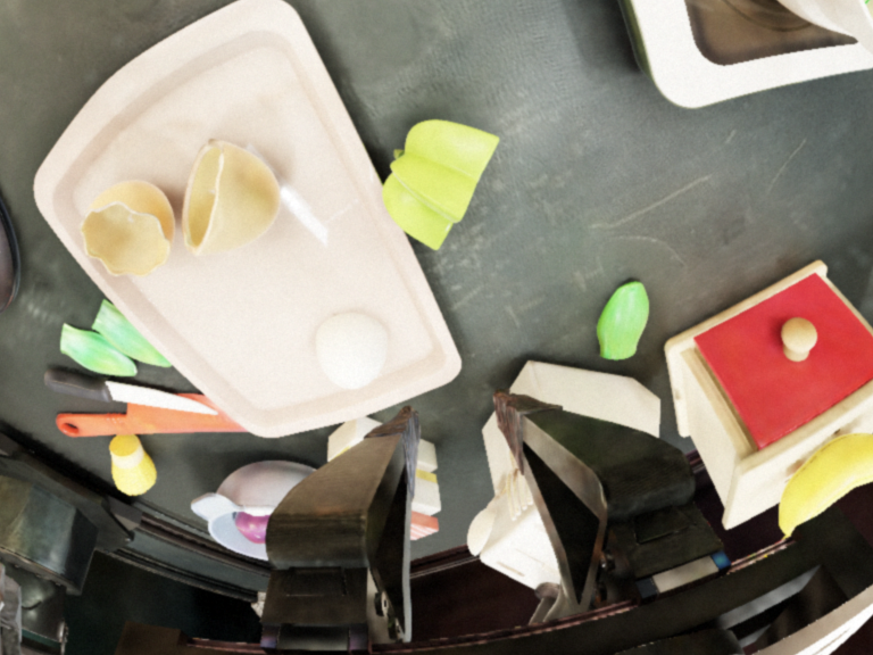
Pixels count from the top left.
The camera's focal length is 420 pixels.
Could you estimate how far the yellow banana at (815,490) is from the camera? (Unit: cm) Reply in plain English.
Measured from the camera, the yellow banana at (815,490) is 18.3 cm away.
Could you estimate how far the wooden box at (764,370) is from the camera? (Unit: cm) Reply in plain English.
Measured from the camera, the wooden box at (764,370) is 21.6 cm away.
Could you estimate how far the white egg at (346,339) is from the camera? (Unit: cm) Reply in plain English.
Measured from the camera, the white egg at (346,339) is 20.0 cm away.
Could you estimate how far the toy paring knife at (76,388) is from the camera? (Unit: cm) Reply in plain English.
Measured from the camera, the toy paring knife at (76,388) is 19.6 cm away.
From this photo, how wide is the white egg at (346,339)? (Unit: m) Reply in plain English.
The physical width of the white egg at (346,339) comes out to 0.037 m.
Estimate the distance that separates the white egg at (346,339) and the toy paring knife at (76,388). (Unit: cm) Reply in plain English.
The segment joining the white egg at (346,339) and the toy paring knife at (76,388) has a length of 19.8 cm.
